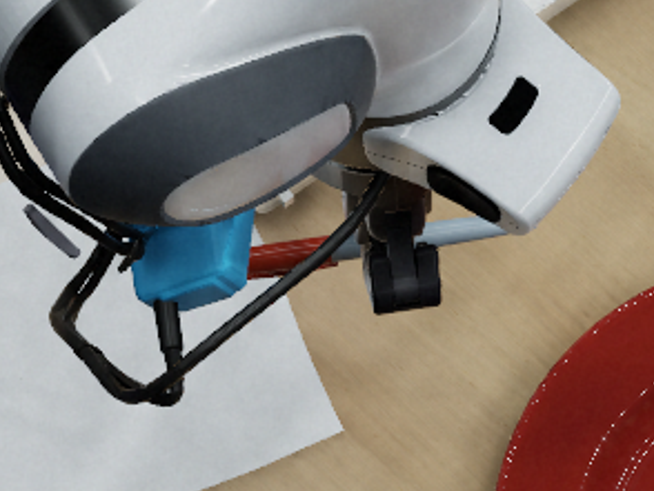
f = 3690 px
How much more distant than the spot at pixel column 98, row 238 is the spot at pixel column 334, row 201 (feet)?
1.0
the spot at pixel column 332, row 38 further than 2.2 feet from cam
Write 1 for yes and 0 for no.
1
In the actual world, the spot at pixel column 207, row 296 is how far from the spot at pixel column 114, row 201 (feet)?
0.4
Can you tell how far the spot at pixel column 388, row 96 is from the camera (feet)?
4.2
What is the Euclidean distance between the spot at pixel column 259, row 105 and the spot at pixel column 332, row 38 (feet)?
0.1
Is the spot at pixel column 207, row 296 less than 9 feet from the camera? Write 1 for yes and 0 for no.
1
